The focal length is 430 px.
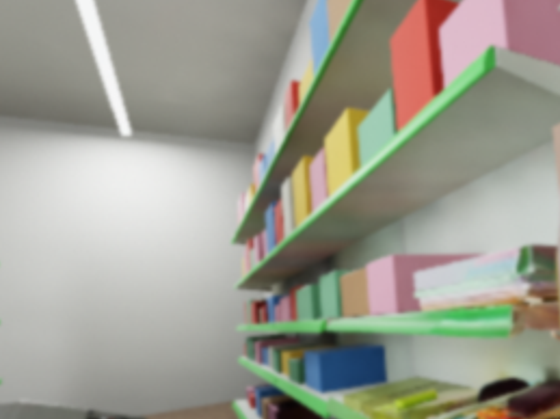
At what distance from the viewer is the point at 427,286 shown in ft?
2.279

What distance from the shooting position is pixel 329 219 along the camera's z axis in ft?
4.775

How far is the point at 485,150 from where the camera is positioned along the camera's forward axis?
82.7 centimetres

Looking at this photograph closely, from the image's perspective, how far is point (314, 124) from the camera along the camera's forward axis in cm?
170.1

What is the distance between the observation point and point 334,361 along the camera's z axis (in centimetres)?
151.5

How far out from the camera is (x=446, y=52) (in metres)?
0.742

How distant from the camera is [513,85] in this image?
588mm

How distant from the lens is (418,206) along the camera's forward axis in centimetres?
128.1
